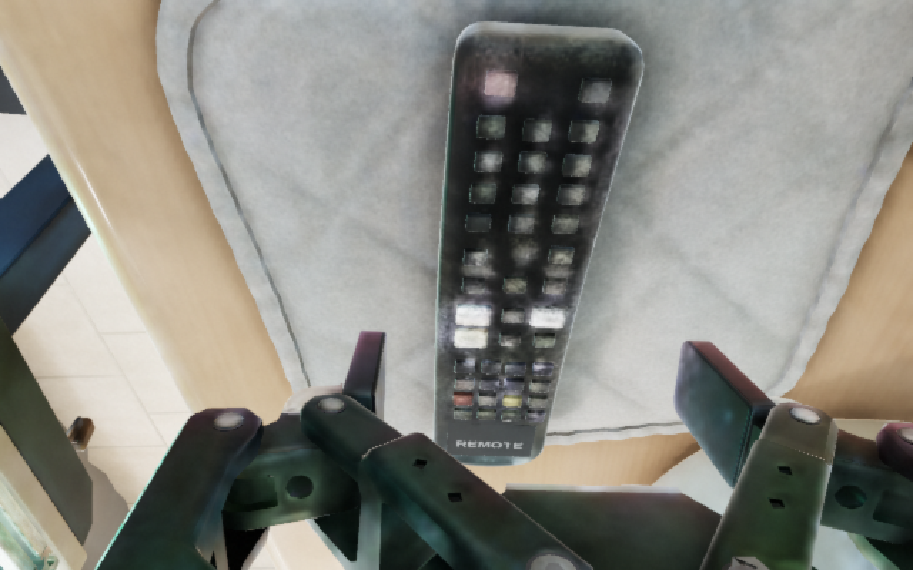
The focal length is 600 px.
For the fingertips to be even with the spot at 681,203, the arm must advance 2.4 centimeters.
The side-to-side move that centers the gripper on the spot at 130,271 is 13.6 centimeters left.
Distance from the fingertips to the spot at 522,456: 8.3 centimeters.
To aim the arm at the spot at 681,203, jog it 5.0 centimeters right and 3.8 centimeters up.
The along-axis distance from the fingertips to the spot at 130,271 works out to 5.0 centimeters.
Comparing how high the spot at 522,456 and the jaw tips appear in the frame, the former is lower.
